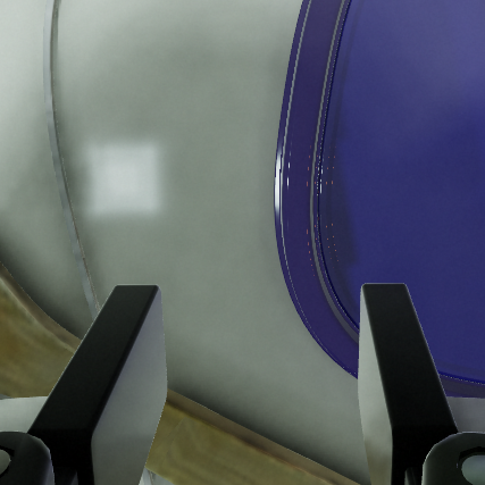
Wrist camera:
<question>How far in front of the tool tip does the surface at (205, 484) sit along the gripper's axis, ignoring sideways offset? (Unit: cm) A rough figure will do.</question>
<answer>6 centimeters</answer>
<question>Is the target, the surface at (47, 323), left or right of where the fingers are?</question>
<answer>Left</answer>
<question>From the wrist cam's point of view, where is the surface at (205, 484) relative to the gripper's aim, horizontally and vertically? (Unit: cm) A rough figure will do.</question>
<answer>Left by 2 centimeters, then down by 8 centimeters</answer>
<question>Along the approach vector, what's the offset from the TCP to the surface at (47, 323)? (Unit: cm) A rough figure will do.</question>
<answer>7 centimeters</answer>
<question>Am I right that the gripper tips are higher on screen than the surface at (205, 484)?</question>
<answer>Yes</answer>
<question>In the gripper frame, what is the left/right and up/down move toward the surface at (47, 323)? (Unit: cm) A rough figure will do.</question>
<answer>Left by 7 centimeters, then down by 4 centimeters</answer>
